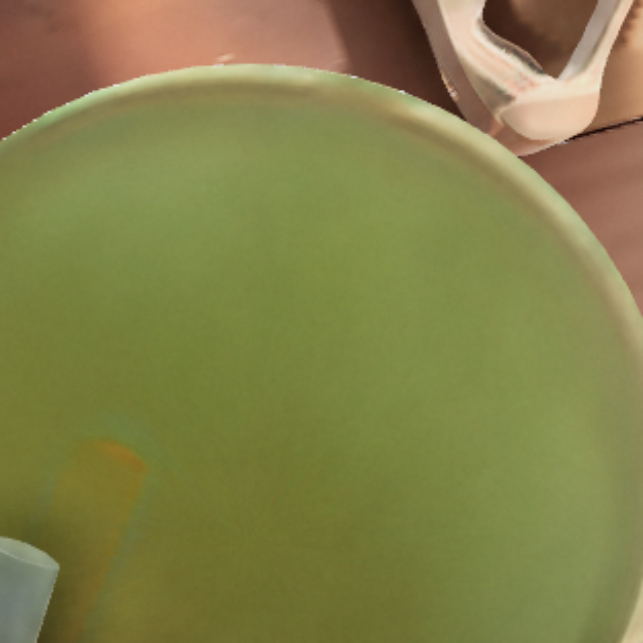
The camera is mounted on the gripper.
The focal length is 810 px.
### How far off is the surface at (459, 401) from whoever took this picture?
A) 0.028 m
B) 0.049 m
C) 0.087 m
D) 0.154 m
C) 0.087 m

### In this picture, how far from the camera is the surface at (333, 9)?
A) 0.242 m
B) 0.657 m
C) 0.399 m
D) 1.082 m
A) 0.242 m

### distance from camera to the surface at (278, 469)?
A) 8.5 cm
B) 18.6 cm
A) 8.5 cm

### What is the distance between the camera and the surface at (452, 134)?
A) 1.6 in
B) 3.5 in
B) 3.5 in

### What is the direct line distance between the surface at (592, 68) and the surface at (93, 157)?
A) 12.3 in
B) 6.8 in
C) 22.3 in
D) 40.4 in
B) 6.8 in

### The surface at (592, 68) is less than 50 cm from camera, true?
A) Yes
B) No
A) Yes

